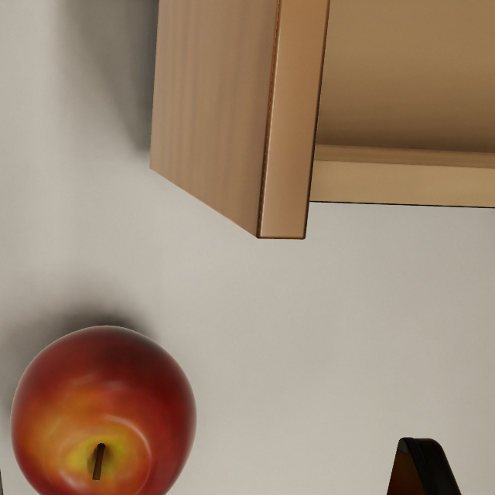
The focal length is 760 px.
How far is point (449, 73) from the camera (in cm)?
31.1
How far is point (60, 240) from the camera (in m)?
0.363
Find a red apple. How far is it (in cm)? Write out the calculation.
Position in the image: (107, 442)
Opposite edges: (10, 410), (196, 410)
Size in pixels = 196 - 10 = 186 px
True size: about 7.9 cm
Distance = focal length * true size / size in pixels = 760 * 7.9 / 186 = 32.3 cm
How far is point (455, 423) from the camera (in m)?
0.427
